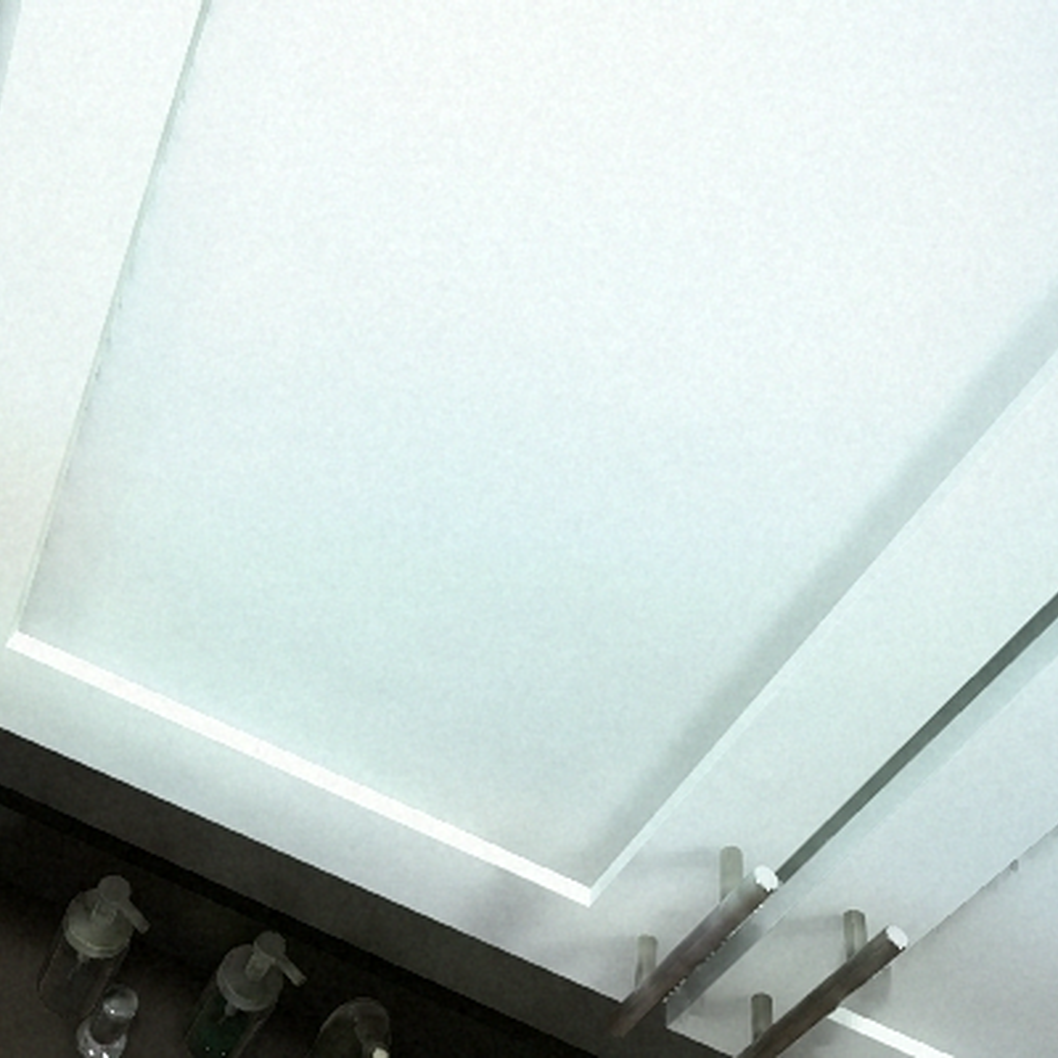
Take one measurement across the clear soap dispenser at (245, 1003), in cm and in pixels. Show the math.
Actual size ≈ 6.0 cm
Edges: (211, 976), (265, 1020)
Size in pixels = √((265 - 211)² + (1020 - 976)²) = 70 px
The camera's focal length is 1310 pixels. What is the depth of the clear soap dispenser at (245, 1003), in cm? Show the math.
Distance = focal length · actual size / size in pixels = 1310 · 6.0 / 70 = 112.3 cm
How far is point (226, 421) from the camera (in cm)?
51.9
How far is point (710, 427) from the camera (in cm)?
47.6
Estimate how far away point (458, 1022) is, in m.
1.225
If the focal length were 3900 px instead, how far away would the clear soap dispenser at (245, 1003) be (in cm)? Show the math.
Distance = focal length · actual size / size in pixels = 3900 · 6.0 / 70 = 334.3 cm
